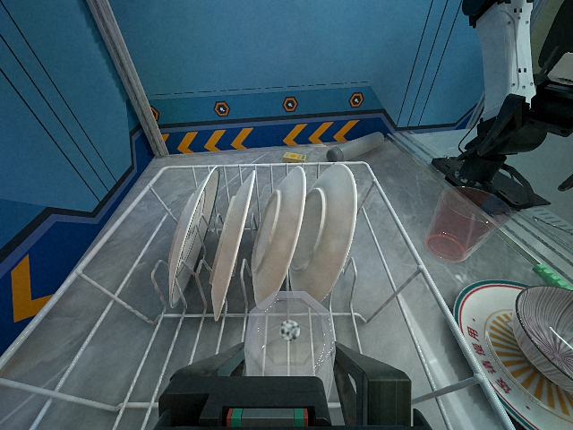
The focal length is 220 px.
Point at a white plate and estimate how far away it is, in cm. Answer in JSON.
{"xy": [227, 250], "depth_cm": 20.2}
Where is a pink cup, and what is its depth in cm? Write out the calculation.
Position in the image: (480, 210)
Edge pixels: (455, 262), (481, 190)
Apparent size = √((481 - 455)² + (262 - 190)²) = 77 px
True size ≈ 11.2 cm
Distance from the camera = focal length × true size / apparent size = 220 × 11.2 / 77 = 32.0 cm
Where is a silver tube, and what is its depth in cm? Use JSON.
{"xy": [364, 145], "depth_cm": 59.3}
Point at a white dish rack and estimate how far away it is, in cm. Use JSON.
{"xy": [503, 421], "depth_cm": 12.5}
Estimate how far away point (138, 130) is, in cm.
62.6
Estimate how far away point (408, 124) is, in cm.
73.1
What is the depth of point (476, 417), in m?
0.212
